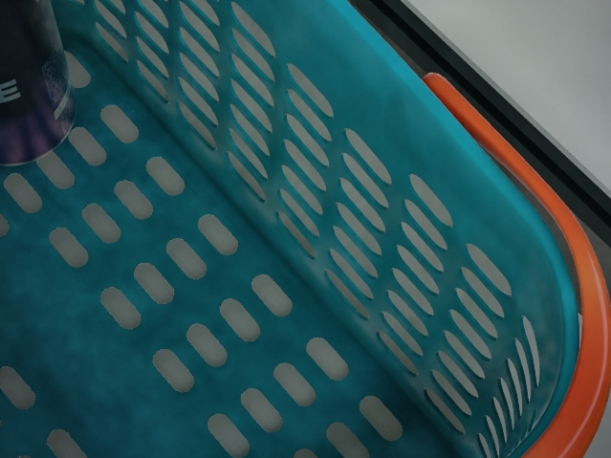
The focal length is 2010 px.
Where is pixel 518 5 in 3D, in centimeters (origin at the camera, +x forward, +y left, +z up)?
(75.1, -8.0, 8.4)

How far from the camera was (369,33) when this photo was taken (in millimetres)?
667

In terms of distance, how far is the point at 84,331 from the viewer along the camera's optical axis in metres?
0.850

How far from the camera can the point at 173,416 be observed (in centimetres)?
83.3

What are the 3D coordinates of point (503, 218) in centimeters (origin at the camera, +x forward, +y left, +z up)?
(65.8, -6.5, 0.3)

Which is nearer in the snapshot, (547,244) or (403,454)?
(547,244)

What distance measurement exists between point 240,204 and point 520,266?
0.715ft

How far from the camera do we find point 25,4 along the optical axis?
2.567 feet

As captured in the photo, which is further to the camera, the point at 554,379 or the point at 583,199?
the point at 583,199

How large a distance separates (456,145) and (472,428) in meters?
0.170

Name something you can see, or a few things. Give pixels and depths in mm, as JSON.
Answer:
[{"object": "teal basket", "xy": [77, 385], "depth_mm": 840}]

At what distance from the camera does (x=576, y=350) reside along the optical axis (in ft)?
2.090

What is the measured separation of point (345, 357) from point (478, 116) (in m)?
0.210

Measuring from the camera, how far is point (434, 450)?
2.697ft

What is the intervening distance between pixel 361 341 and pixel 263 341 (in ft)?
0.138

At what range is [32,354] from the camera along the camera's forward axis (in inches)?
33.36

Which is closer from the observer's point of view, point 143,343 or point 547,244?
point 547,244

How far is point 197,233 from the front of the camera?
86.7 centimetres
